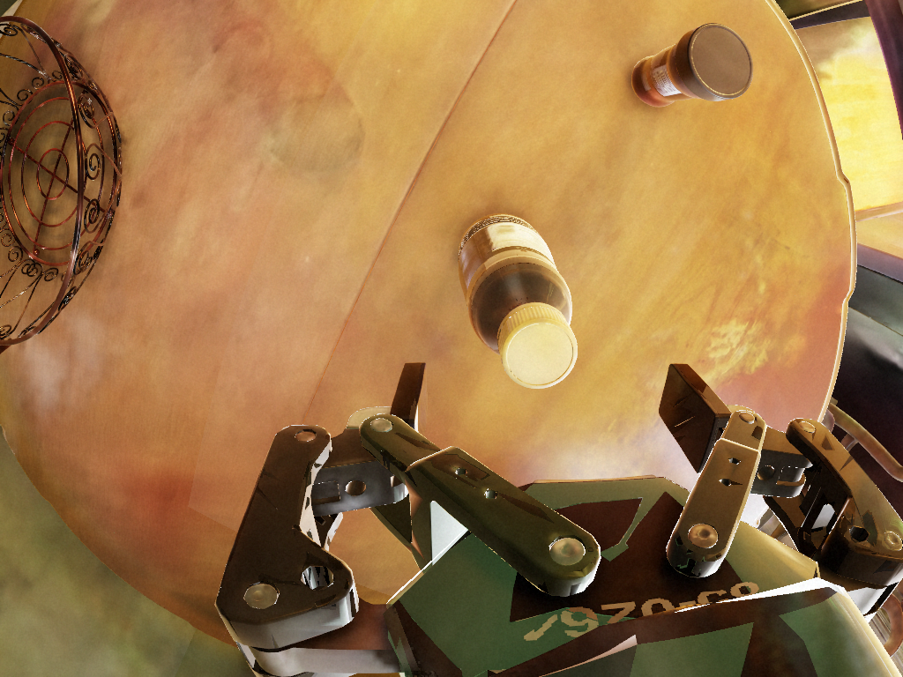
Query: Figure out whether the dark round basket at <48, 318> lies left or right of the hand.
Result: Left
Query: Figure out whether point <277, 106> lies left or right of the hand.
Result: Left
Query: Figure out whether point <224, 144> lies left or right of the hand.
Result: Left
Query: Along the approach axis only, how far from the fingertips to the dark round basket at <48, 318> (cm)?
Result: Approx. 11 centimeters
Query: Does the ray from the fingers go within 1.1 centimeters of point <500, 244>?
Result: No
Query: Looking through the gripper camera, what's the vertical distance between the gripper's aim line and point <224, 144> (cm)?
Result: Up by 10 centimeters
